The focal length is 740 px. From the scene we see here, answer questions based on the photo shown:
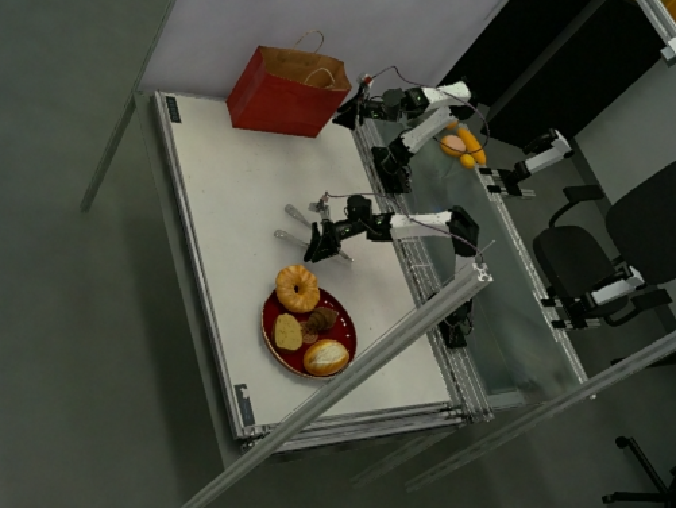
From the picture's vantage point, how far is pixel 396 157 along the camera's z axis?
8.380ft

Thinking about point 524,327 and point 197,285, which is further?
point 524,327

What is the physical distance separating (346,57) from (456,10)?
40.7 centimetres

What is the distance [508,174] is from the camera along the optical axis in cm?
303.4

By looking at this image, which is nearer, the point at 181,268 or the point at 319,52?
the point at 181,268

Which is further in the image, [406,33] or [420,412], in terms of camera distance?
[406,33]

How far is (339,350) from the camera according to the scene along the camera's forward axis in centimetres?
205.2

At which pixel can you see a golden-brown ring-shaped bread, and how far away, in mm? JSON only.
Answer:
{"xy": [311, 296], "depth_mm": 2121}

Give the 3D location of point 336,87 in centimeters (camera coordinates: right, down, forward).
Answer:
(-0.4, -55.7, 247.0)

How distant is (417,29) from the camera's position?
2.535m

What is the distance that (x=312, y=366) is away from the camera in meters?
2.003

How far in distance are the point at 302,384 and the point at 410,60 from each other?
129.2 centimetres

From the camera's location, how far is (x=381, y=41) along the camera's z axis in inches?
99.68

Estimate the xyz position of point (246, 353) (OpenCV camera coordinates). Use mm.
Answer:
(-244, 264, 1970)

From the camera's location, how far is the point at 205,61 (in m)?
2.364

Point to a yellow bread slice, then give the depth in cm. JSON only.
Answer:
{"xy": [282, 328], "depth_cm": 203.5}

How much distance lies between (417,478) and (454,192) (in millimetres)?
1111

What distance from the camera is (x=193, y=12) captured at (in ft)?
7.149

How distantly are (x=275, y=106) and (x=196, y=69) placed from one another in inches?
11.33
